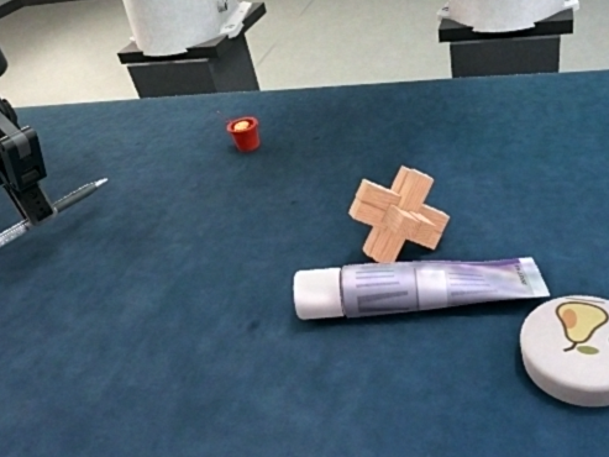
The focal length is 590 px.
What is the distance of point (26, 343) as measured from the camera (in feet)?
1.51

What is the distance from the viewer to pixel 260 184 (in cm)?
57.9

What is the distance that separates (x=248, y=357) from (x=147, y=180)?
29.7 cm

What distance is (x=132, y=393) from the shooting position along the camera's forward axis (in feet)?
1.30

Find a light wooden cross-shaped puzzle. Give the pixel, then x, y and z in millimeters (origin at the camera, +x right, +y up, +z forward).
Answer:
(389, 213), at (60, 11, 415)

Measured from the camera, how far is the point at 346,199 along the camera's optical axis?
20.70 inches

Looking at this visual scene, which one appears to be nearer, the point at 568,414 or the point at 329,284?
the point at 568,414

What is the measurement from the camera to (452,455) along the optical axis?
305 millimetres

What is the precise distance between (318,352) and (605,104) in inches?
15.62

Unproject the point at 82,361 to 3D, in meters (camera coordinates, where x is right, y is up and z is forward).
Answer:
(-0.154, -0.093, 0.432)

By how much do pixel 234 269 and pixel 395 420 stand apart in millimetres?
198

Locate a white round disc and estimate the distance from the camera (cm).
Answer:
[598, 369], 30.3 cm

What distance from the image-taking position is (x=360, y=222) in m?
0.49

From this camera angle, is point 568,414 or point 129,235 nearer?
point 568,414

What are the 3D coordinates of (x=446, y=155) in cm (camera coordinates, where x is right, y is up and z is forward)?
(13.4, 6.9, 55.1)

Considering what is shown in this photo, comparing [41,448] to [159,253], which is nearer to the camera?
[41,448]

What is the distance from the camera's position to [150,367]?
411 millimetres

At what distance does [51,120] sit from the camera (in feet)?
2.72

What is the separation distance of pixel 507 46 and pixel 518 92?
160mm
